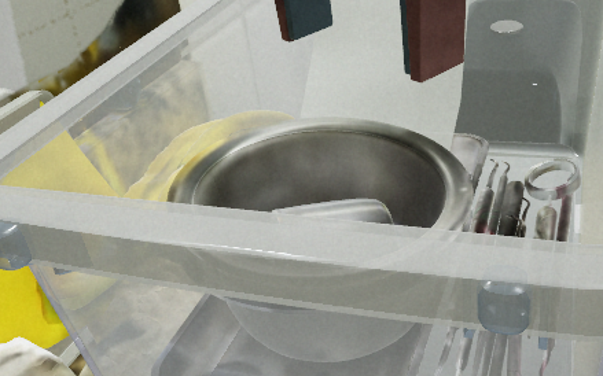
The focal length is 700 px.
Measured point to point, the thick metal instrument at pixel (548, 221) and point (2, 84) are 27 centimeters apart.
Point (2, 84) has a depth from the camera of 35 centimeters.
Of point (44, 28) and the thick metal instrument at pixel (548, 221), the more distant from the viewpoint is point (44, 28).
